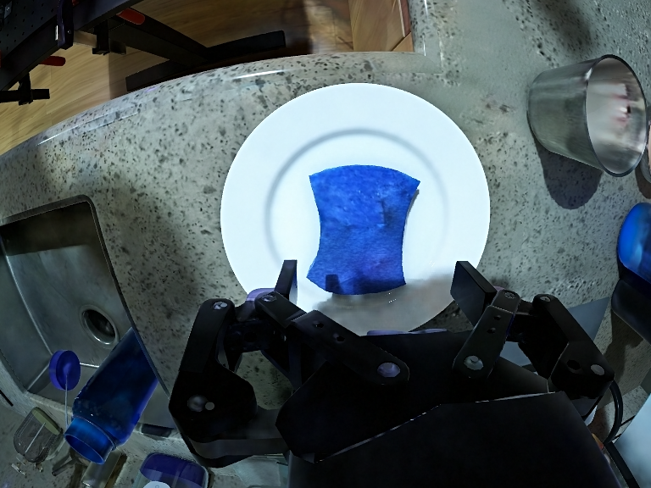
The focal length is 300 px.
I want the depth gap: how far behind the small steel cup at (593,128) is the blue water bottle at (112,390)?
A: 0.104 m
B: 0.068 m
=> A
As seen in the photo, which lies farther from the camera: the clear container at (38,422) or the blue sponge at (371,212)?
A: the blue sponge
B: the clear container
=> B
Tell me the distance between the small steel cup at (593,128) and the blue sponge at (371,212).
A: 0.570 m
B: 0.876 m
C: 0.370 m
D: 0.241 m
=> D
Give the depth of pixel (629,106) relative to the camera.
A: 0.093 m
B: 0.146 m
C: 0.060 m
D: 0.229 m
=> B
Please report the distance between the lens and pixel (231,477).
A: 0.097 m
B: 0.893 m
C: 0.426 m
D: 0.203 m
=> C
